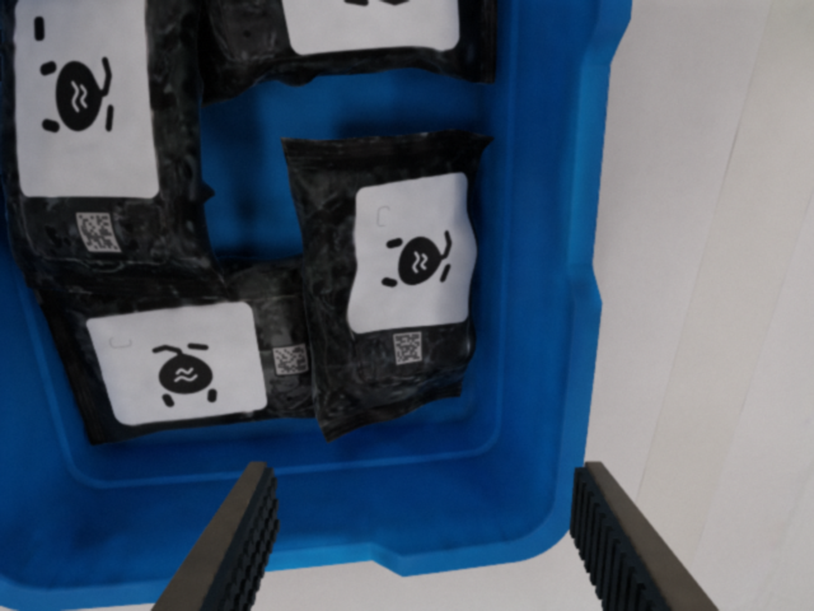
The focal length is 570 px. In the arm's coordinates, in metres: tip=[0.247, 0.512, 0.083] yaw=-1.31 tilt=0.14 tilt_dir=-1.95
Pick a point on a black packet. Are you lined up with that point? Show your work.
Black packet: pixel (365, 349)
Spot straight below the gripper: (393, 340)
Offset right in the image: about -0.013 m
Offset up in the image: about -0.001 m
Image right, in the arm's axes = (cos(yaw), sin(yaw)) = (cos(-1.31), sin(-1.31)) = (0.258, -0.966)
Image up, in the arm's axes = (-sin(yaw), cos(yaw)) = (0.966, 0.258)
Move = offset right * image right + offset up * image up = -0.013 * (0.258, -0.966) + (-0.001) * (0.966, 0.258) = (-0.004, 0.012) m
Goal = tip + move = (0.247, 0.512) + (-0.004, 0.012) = (0.243, 0.524) m
Distance to move = sqrt((-0.004)^2 + 0.012^2) = 0.013 m
Lined up (within 0.02 m)? 0.013 < 0.02, so yes
